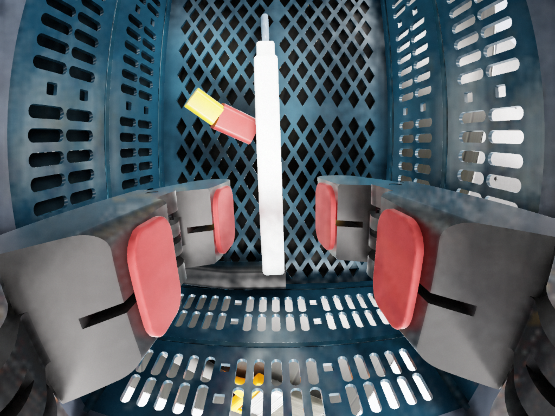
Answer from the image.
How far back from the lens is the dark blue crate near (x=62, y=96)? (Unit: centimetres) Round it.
The dark blue crate near (x=62, y=96) sits about 8 centimeters away.
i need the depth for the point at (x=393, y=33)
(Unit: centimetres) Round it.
16 centimeters or so.
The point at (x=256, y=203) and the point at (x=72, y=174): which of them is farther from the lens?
My answer is the point at (x=256, y=203).
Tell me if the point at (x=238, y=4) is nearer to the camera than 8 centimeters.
no
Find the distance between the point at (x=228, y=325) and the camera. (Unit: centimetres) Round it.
That's 16 centimeters.
